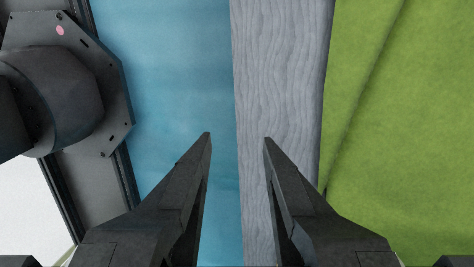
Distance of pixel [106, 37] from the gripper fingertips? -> 283 millimeters.
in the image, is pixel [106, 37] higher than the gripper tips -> Yes.
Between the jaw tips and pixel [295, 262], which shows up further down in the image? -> Pixel [295, 262].
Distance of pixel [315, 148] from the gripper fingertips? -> 83 millimeters.
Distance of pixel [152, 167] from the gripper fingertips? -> 303 millimeters.
